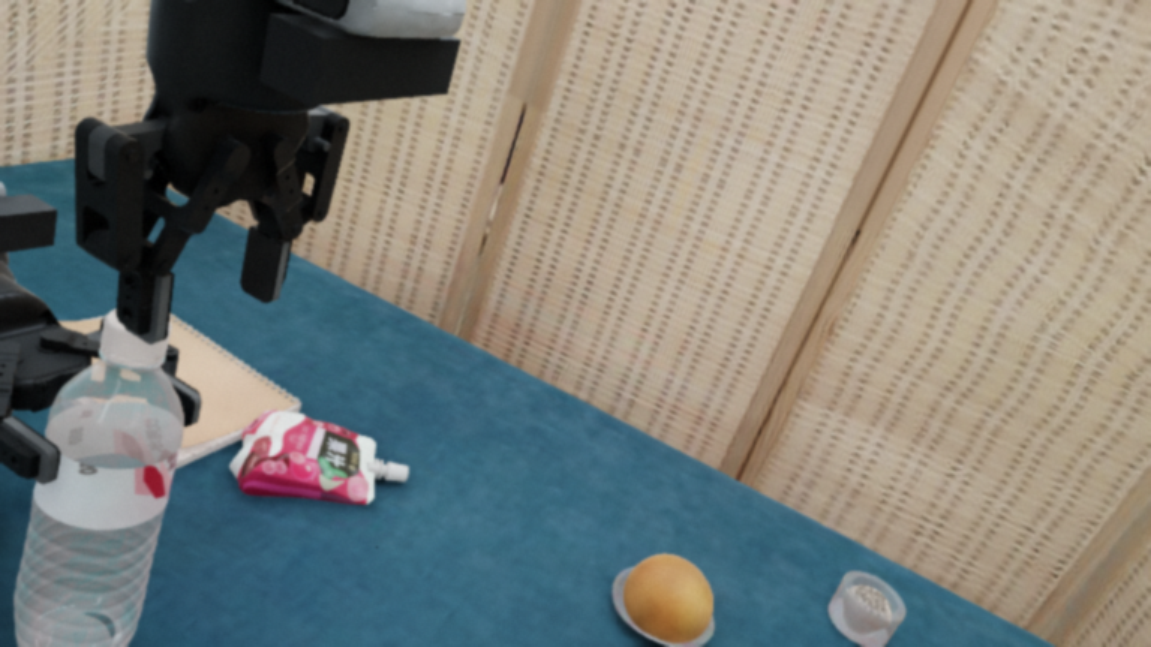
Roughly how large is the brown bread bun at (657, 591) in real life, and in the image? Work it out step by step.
True size: about 7.4 cm
Endpoints: (626, 576), (710, 618)
Apparent size = sqrt((710 - 626)^2 + (618 - 576)^2) = 94 px
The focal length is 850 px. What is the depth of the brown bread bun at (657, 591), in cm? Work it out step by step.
Depth = focal length * true size / apparent size = 850 * 7.4 / 94 = 66.9 cm
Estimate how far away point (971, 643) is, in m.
0.82
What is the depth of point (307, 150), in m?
0.45
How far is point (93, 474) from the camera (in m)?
0.45
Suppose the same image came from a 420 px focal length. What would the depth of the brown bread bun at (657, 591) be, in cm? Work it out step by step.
Depth = focal length * true size / apparent size = 420 * 7.4 / 94 = 33.1 cm
